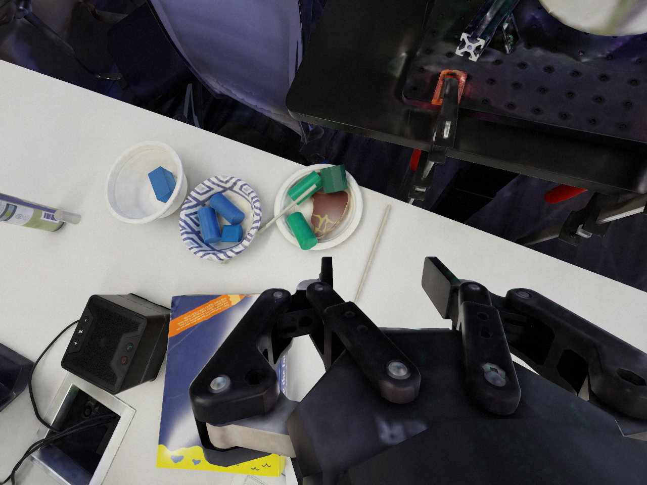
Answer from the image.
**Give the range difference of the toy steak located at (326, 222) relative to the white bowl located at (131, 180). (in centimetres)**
Approximately -6.9 cm

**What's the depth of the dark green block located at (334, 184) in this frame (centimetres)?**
Approximately 41.6 cm

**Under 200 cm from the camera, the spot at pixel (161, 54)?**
Yes

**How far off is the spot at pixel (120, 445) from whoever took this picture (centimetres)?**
Approximately 43.5 cm

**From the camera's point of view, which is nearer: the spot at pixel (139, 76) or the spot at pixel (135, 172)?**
The spot at pixel (135, 172)

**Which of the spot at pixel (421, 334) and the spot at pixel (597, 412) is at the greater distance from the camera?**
The spot at pixel (421, 334)

